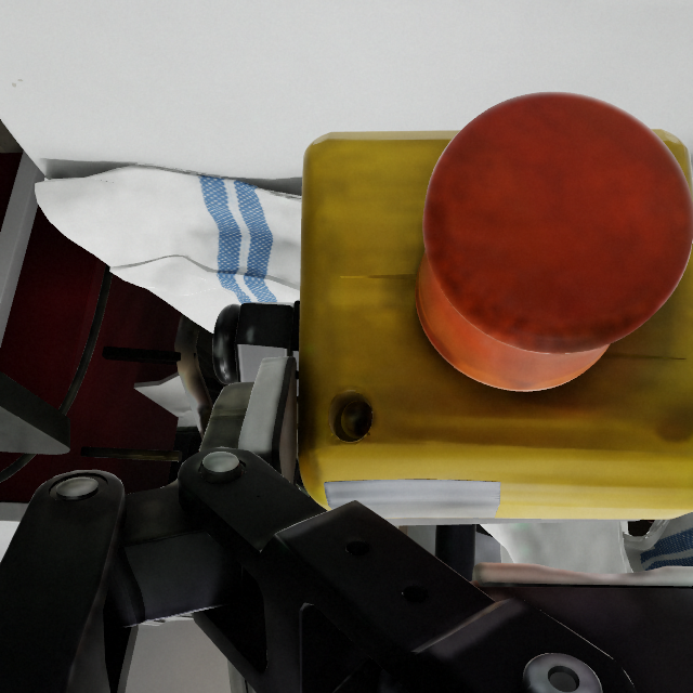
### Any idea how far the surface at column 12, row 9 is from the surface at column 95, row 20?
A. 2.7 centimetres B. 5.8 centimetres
A. 2.7 centimetres

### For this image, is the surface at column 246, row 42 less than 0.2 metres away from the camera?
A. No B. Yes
A. No

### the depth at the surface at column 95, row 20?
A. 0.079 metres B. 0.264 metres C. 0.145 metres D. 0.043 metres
B. 0.264 metres

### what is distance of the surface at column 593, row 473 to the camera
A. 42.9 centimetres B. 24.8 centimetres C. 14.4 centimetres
C. 14.4 centimetres

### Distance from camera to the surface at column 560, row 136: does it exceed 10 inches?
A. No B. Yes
A. No

